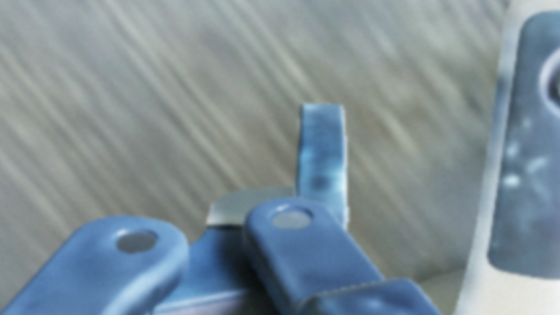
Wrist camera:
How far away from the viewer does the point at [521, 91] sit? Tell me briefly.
It's about 5.9 in away.

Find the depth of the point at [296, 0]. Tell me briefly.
7.2 in, roughly.

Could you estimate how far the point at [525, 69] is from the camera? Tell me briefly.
Estimated at 5.8 in.

